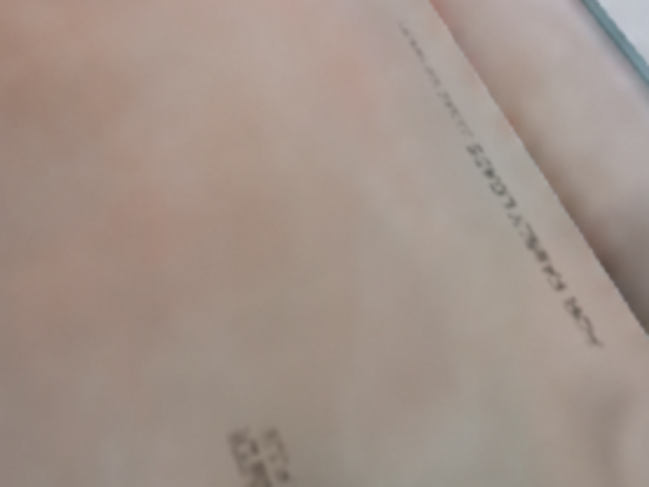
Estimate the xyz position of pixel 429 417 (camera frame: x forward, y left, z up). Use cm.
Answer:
(13.7, -2.1, -3.3)

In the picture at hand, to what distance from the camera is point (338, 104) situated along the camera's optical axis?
165mm

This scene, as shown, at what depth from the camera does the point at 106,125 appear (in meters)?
0.150

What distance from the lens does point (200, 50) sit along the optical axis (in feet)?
0.535

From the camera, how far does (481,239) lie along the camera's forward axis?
0.157m

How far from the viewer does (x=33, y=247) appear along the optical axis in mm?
138

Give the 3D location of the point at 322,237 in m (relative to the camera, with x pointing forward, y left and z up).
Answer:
(0.149, 0.000, 0.002)

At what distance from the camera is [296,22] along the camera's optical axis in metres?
0.173

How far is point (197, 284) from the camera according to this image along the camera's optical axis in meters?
0.139

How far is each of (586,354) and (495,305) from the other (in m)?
0.023

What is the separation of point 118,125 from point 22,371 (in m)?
0.053

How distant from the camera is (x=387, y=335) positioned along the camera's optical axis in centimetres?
14.2

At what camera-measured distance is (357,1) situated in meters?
0.182

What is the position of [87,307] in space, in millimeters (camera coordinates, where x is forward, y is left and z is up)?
(134, 43, -11)
